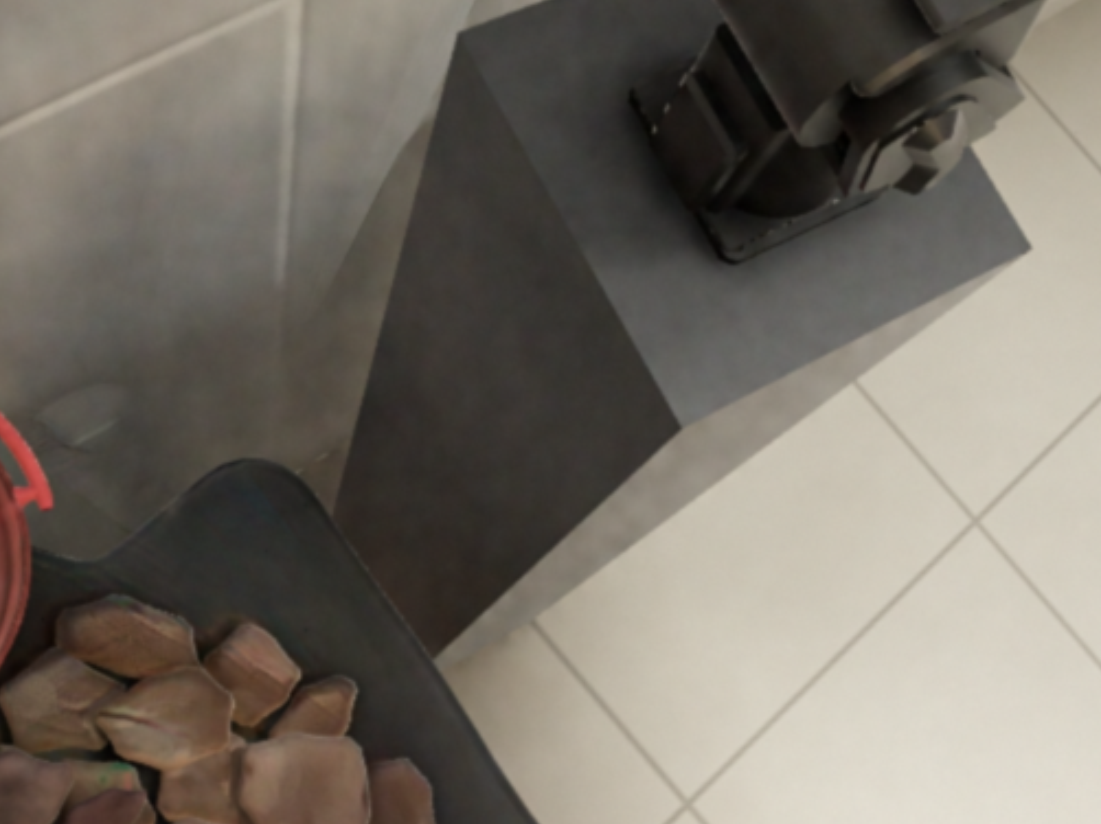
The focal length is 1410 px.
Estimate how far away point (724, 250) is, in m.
0.43
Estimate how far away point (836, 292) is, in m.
0.44
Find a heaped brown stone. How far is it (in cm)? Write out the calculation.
Position in the image: (275, 676)
Opposite edges: (222, 642), (276, 707)
Size in pixels = sqrt((276 - 222)^2 + (707 - 642)^2) = 85 px
Physical size ≈ 3.3 cm
Depth = focal length * physical size / size in pixels = 1410 * 3.3 / 85 = 54.7 cm
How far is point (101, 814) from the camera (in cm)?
50.2
